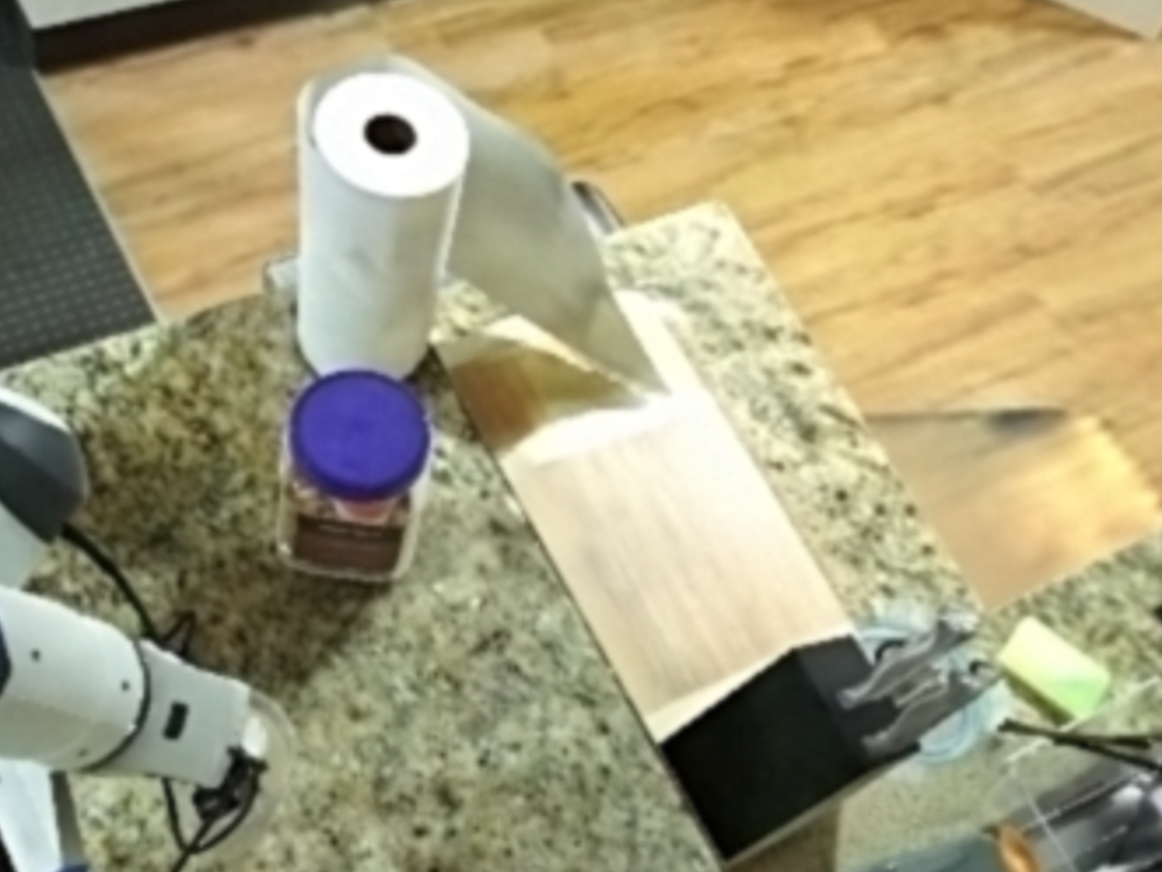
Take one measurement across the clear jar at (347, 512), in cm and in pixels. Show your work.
True size ~ 11.5 cm
Edge pixels: (280, 501), (419, 524)
Apparent size = sqrt((419 - 280)**2 + (524 - 501)**2) = 141 px
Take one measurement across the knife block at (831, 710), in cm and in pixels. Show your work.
True size ~ 13.9 cm
Edge pixels: (792, 648), (874, 780)
Apparent size = sqrt((874 - 792)**2 + (780 - 648)**2) = 155 px
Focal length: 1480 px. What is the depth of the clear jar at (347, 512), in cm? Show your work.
Distance from the camera = focal length * true size / apparent size = 1480 * 11.5 / 141 = 120.7 cm
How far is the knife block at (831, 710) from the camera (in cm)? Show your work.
Distance from the camera = focal length * true size / apparent size = 1480 * 13.9 / 155 = 132.7 cm
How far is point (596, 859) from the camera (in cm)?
129.5
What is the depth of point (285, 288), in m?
1.440
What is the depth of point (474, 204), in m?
1.386
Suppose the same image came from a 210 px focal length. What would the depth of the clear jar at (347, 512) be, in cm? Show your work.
Distance from the camera = focal length * true size / apparent size = 210 * 11.5 / 141 = 17.1 cm
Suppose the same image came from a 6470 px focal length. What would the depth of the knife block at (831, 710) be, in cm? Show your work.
Distance from the camera = focal length * true size / apparent size = 6470 * 13.9 / 155 = 580.2 cm
